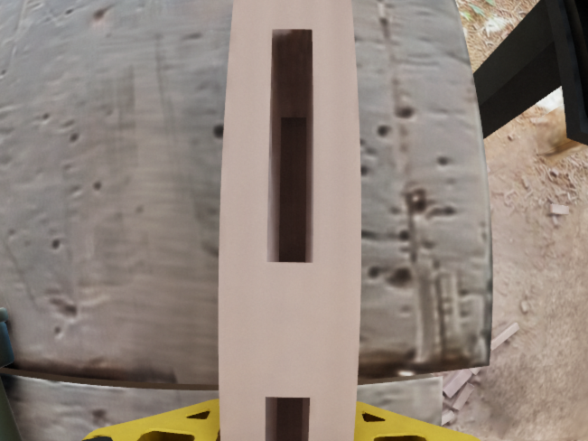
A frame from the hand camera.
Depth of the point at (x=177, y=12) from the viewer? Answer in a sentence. The estimated depth of the point at (x=177, y=12) from the camera is 164 mm.
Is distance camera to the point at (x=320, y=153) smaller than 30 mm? no
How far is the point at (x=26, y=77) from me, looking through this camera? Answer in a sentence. From the lens, the point at (x=26, y=77) is about 161 mm away.
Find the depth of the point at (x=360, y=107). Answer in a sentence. The point at (x=360, y=107) lies at roughly 158 mm from the camera.
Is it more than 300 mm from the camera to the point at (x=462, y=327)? no
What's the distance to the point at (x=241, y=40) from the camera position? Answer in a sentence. The camera sees the point at (x=241, y=40) at a depth of 65 mm.
